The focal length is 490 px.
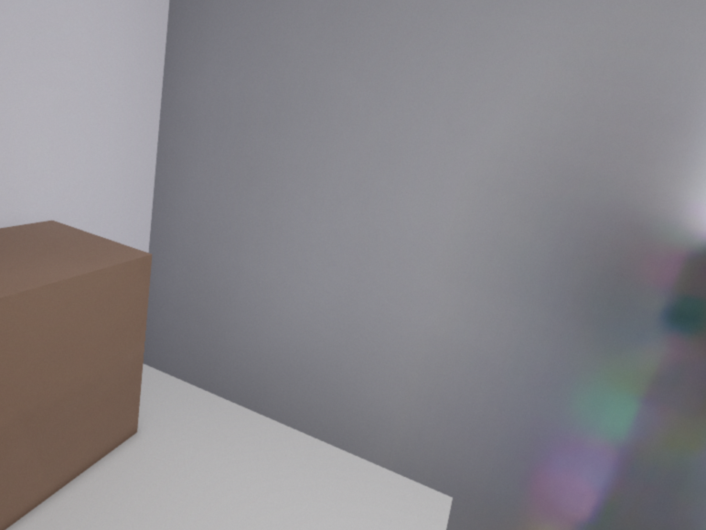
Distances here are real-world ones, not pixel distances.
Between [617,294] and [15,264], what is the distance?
101.1 centimetres

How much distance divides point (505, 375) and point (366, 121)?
0.601 m

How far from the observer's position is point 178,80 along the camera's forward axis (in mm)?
1123

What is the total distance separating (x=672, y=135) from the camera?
2.806 ft

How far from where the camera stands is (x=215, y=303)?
123.0 centimetres

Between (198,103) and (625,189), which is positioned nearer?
(625,189)

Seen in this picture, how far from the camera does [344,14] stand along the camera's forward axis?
97.5 cm

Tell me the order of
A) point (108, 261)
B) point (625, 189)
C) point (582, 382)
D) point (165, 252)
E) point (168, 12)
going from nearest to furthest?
point (108, 261)
point (625, 189)
point (582, 382)
point (168, 12)
point (165, 252)

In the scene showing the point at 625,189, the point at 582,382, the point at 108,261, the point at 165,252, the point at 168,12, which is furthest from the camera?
the point at 165,252

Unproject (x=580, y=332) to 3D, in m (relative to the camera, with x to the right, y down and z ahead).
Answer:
(0.436, 0.131, 0.970)

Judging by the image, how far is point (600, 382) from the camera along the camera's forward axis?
3.212ft

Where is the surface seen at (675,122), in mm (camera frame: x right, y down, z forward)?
(535, -238, 850)

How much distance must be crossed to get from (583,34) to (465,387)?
0.707 metres

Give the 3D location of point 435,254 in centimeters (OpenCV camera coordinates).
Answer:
(17.0, -2.1, 102.4)

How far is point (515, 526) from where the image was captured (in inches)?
43.41

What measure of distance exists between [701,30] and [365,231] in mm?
654

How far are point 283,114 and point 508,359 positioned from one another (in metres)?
0.704

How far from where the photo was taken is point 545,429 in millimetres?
1033

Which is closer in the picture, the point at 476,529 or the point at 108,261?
the point at 108,261

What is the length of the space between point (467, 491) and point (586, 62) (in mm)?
907

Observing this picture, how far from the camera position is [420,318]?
106.5 centimetres

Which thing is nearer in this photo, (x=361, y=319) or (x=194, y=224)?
(x=361, y=319)

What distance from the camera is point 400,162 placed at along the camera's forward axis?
39.58 inches
